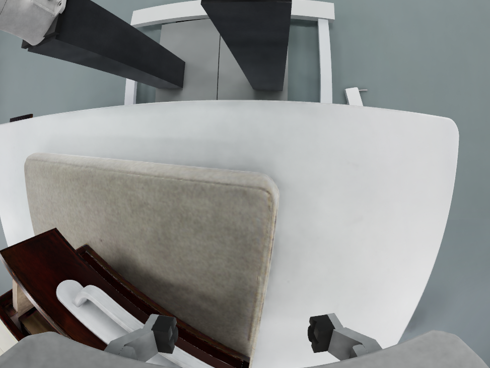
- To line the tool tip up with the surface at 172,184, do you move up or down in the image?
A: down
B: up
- B
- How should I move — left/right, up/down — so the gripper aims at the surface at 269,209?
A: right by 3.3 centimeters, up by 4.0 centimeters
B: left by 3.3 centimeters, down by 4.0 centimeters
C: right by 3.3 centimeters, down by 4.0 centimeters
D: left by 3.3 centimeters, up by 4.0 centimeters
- A
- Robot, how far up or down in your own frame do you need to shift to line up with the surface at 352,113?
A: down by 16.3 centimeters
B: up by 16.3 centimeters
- B
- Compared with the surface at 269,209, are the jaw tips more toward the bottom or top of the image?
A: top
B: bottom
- B
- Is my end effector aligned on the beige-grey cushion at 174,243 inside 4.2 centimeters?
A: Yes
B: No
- B
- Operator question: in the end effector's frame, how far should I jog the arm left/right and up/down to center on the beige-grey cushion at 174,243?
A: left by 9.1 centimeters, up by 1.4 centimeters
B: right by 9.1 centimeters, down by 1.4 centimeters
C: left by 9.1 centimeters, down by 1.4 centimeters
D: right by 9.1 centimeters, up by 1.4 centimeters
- C
